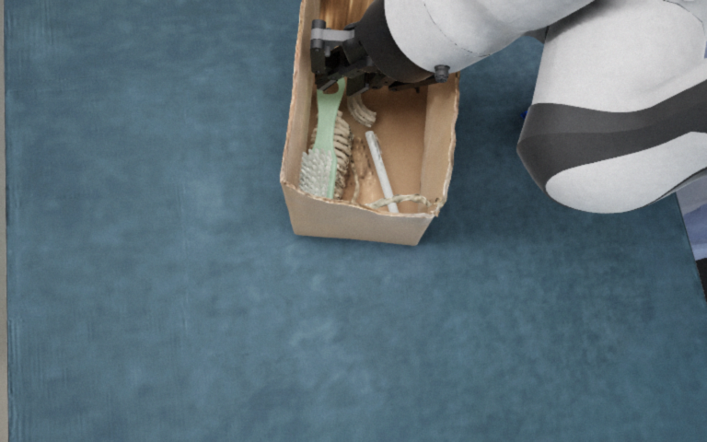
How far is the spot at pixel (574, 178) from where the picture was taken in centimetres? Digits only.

35.1

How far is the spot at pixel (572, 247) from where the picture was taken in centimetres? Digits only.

64.3

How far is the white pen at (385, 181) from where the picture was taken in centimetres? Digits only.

63.0

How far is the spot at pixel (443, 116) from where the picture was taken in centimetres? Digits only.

53.6

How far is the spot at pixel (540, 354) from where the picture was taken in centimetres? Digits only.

61.3

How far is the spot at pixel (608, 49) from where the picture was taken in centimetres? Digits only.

34.4

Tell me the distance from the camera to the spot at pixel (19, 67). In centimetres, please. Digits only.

64.7

